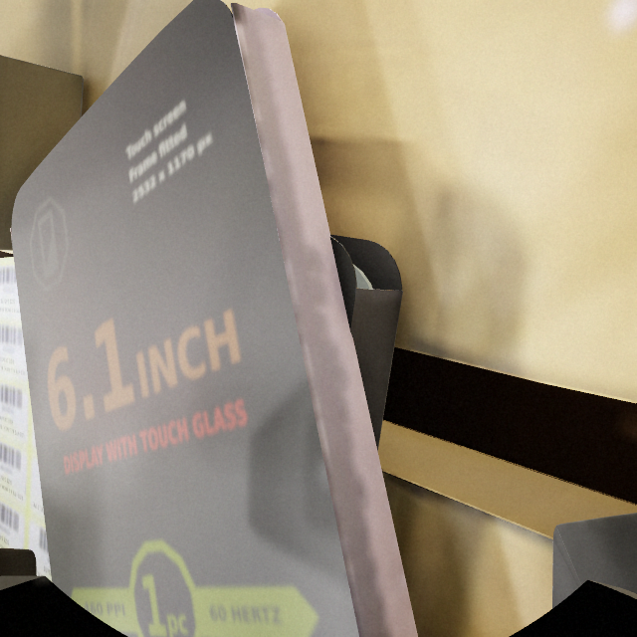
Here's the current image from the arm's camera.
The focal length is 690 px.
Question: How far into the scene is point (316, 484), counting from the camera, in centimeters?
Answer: Approximately 10 cm

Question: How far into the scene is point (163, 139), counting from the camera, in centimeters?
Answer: Approximately 12 cm

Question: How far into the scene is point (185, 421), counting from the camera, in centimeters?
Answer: Approximately 12 cm

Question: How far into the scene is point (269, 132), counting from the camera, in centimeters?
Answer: Approximately 11 cm

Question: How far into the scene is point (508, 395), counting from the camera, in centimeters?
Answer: Approximately 13 cm

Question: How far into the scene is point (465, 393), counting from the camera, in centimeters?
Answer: Approximately 13 cm

